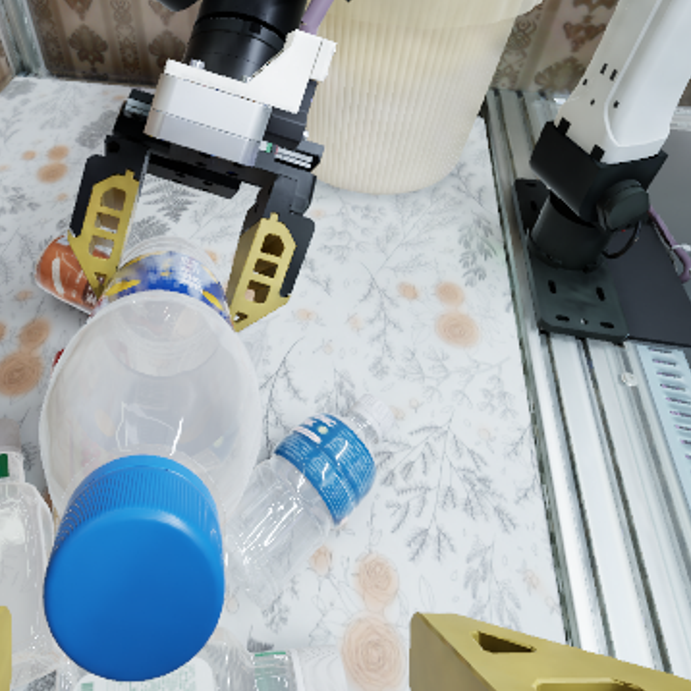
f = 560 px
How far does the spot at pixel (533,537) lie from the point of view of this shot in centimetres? 48.1
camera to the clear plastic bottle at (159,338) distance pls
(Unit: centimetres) 13.7
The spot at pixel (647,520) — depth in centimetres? 50.3
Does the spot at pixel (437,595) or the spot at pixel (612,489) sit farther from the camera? spot at pixel (612,489)
